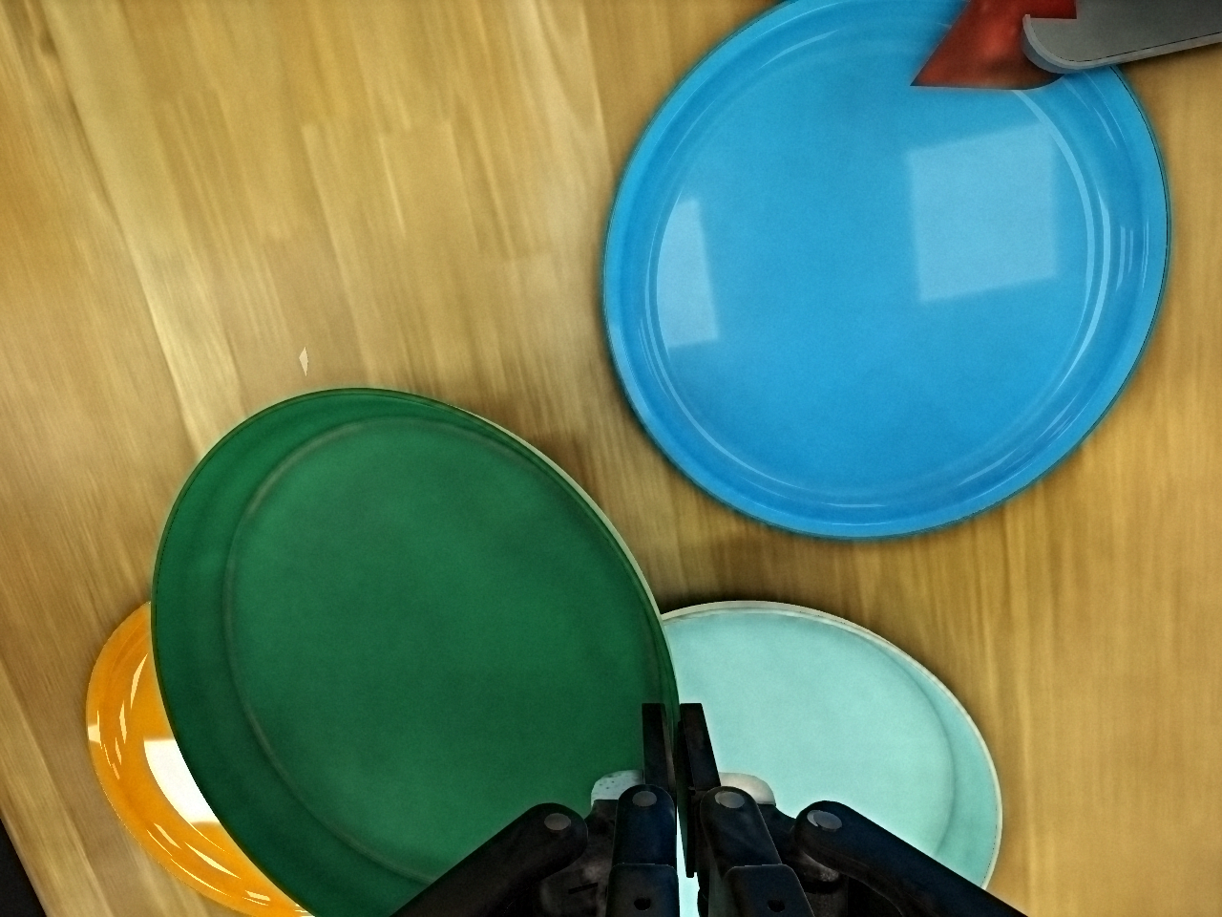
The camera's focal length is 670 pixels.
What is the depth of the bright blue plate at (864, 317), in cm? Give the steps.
Actual span ≈ 17.8 cm
Opposite edges: (601, 269), (1168, 269)
Span in the image = 1168 - 601 = 567 px
Depth = focal length * actual span / span in the image = 670 * 17.8 / 567 = 21.0 cm
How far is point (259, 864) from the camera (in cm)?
23.0
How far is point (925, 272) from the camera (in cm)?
22.2
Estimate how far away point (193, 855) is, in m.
0.321
